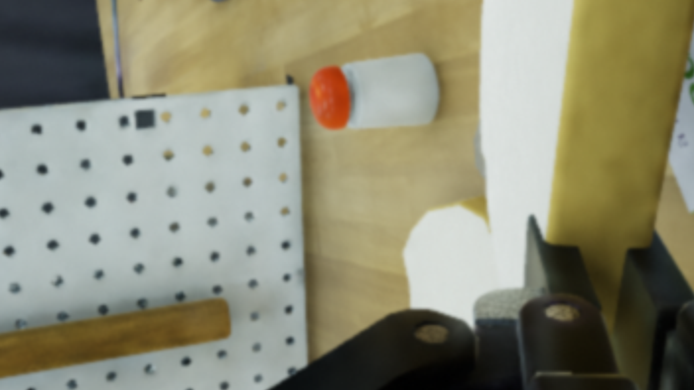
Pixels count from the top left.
[INFO] nearer the camera, the hammer at pixel (176, 327) or the small white bottle at pixel (375, 105): small white bottle
[INFO] pixel (555, 247) range from camera (inches): 5.9
[INFO] lens-to-pixel (81, 345) distance (inches): 21.9
[INFO] direct distance the small white bottle at pixel (375, 105)–the hammer at pixel (176, 327) (inches): 9.8
[INFO] pixel (487, 2) vs pixel (523, 6) nearer: pixel (523, 6)
[INFO] pixel (541, 223) camera distance (inches): 6.1
[INFO] camera depth of pixel (26, 134) (inches): 21.3
[INFO] depth of pixel (217, 347) (inches): 24.9
